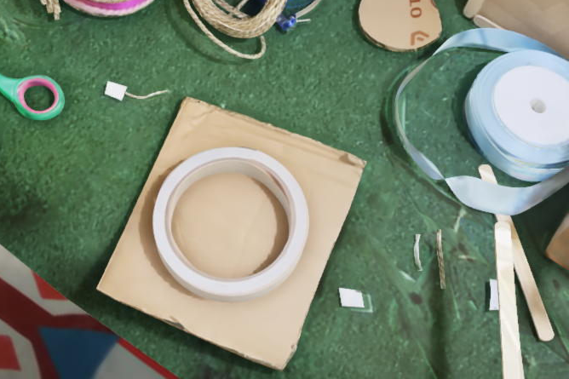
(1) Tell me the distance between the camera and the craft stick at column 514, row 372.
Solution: I'd estimate 50.0 cm.
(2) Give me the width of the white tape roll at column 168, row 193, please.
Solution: Somewhere near 9.7 cm.
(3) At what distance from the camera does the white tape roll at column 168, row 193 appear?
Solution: It's about 58.1 cm away.
